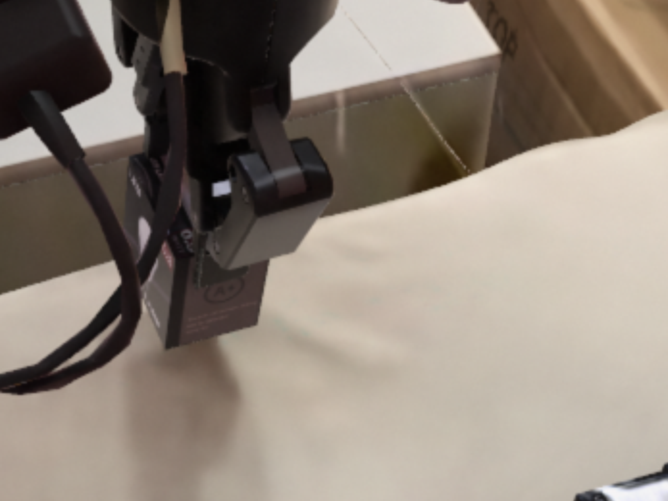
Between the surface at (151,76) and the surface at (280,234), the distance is 77 mm.
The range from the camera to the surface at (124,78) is 1102 mm.
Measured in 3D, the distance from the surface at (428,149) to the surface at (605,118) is 136 mm.
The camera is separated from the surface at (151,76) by 592 mm.
